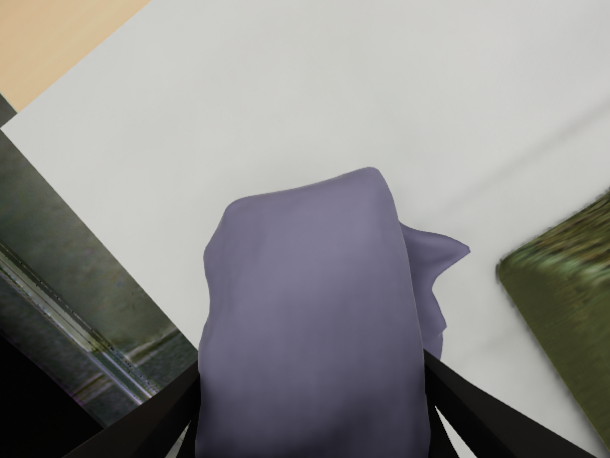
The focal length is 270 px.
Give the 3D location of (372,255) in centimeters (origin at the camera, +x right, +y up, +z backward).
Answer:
(1.8, -0.7, -6.9)

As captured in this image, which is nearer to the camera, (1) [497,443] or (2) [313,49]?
(1) [497,443]

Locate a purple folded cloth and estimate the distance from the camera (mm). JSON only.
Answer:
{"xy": [292, 358], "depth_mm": 65}

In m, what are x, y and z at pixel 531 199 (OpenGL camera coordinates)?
(0.136, 0.017, -0.155)

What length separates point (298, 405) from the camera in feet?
0.209

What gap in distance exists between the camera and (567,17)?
0.142 meters

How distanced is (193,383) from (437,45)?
0.615 feet

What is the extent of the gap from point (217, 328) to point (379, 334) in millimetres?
43

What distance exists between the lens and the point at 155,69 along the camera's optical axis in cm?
15.1

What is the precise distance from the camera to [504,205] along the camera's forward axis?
156 mm

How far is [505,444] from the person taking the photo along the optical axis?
0.047m

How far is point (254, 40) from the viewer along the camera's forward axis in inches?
5.82

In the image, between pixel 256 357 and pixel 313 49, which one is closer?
pixel 256 357

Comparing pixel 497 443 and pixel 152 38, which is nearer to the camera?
pixel 497 443

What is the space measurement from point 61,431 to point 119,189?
1.027 meters

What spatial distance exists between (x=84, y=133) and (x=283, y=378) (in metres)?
0.171

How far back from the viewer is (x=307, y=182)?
0.157 m

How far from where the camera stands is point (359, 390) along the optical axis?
64 mm
